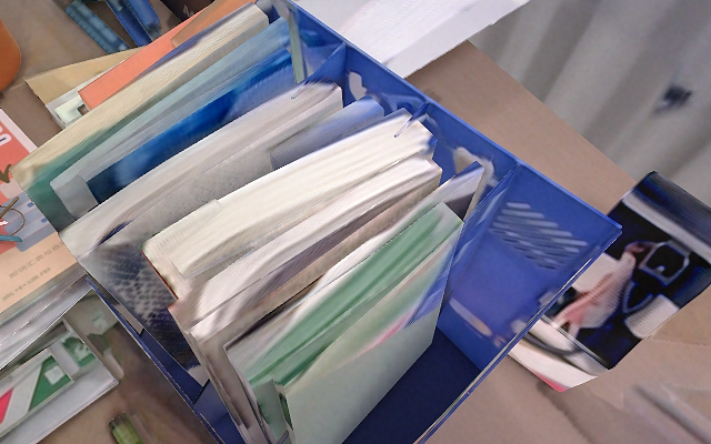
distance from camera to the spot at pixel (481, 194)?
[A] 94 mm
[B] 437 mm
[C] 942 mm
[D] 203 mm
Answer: [B]
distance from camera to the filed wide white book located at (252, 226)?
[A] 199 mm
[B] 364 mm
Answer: [B]
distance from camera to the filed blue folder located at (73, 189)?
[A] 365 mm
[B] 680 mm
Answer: [A]
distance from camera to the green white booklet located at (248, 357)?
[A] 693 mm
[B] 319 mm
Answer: [B]
